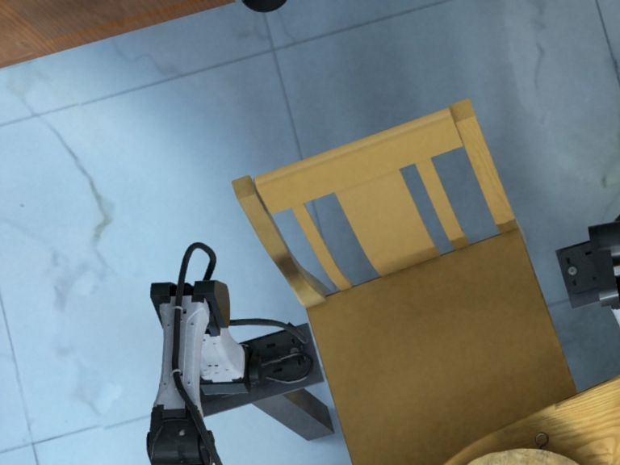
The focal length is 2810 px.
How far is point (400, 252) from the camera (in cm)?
453.7
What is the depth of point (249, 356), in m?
4.218
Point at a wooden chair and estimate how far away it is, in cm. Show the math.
Pixel: (394, 331)
Opposite edges: (313, 332), (525, 245)
Apparent span = sqrt((525 - 313)^2 + (332 - 245)^2) = 229 px
Physical span: about 38.2 cm
Depth = focal length * physical span / apparent span = 2810 * 38.2 / 229 = 468.7 cm
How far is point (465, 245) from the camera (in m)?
4.649
